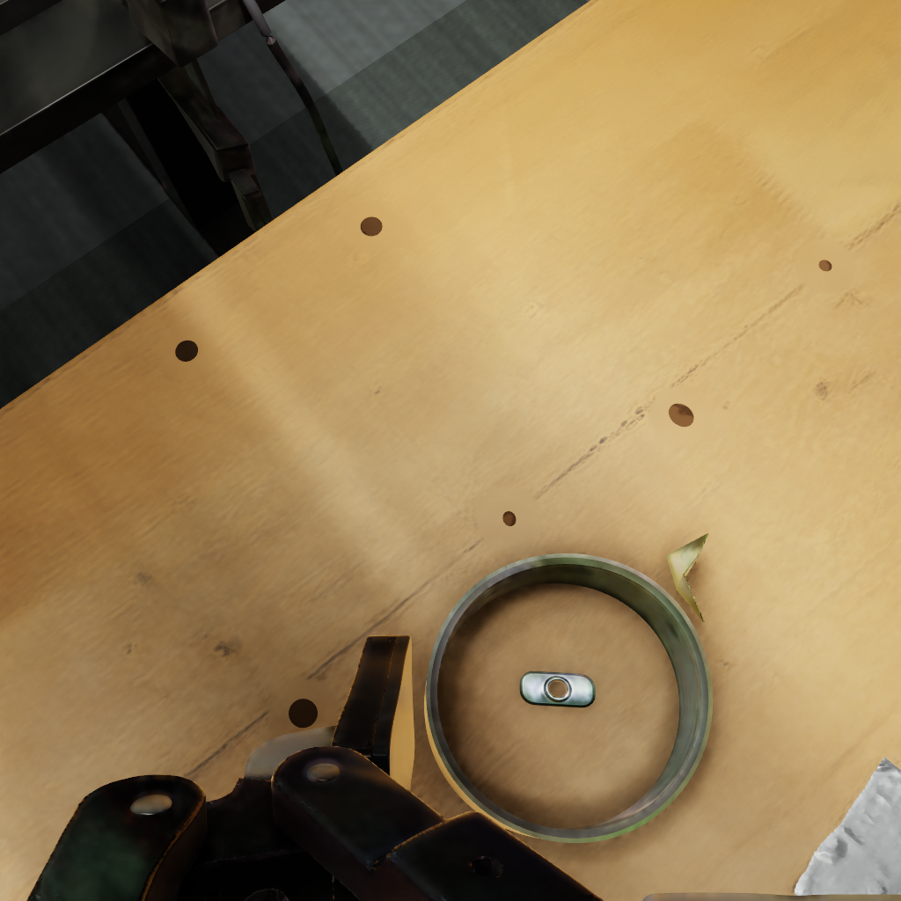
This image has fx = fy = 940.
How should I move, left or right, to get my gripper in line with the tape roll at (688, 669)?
right
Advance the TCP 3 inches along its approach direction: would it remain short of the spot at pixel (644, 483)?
Yep.
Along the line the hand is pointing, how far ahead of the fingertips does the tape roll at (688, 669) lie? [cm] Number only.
10.8
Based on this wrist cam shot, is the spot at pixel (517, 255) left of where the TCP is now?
Yep.
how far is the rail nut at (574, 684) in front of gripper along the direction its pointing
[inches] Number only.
4.6
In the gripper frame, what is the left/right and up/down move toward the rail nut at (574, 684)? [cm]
0.2 left, 6.3 down
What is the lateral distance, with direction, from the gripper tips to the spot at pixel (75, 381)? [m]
0.174 left
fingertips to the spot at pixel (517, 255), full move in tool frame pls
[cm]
1.9 left, 6.6 up, 19.4 forward
